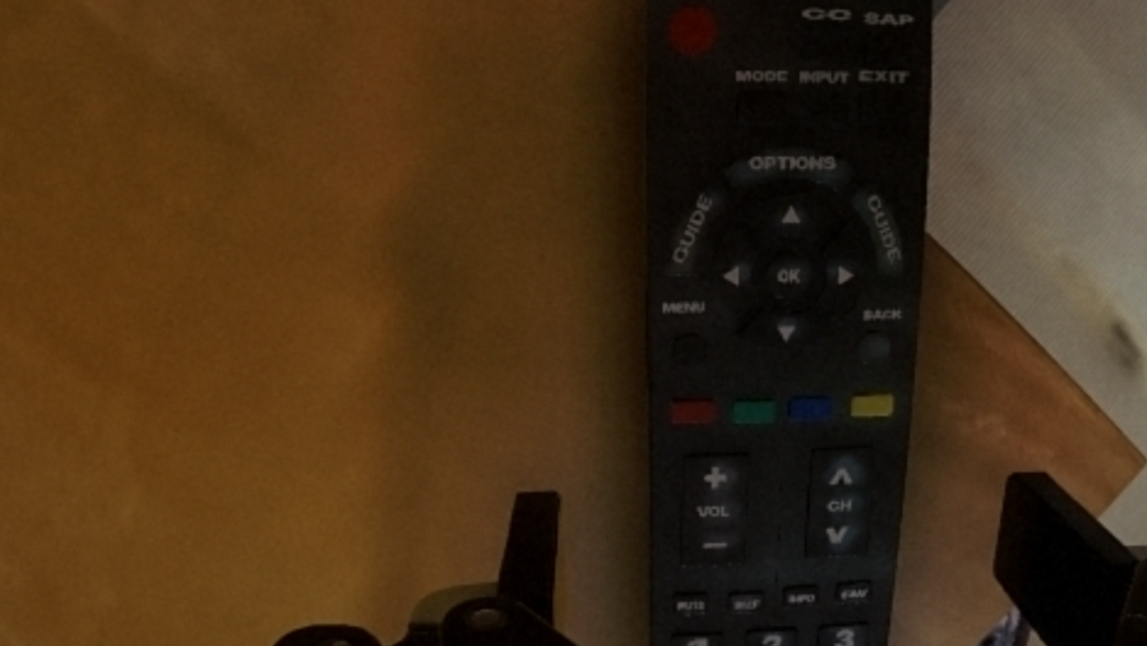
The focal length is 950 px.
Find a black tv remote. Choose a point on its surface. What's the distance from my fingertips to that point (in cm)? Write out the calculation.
Where the fingertips would meet: pixel (780, 507), depth ≈ 17.0 cm
Black tv remote: pixel (793, 241), depth ≈ 15.1 cm
Ahead = object depth - fingertip depth = 15.1 - 17.0 = -1.9 cm
Right of the fingertips ≈ 0.0 cm
Down from the fingertips ≈ -4.5 cm
Distance = √(ahead² + right² + down²) = √((-1.9)² + 0.0² + (-4.5)²) = 4.9 cm
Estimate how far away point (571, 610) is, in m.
0.201
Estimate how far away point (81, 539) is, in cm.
18.8
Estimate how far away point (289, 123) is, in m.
0.162
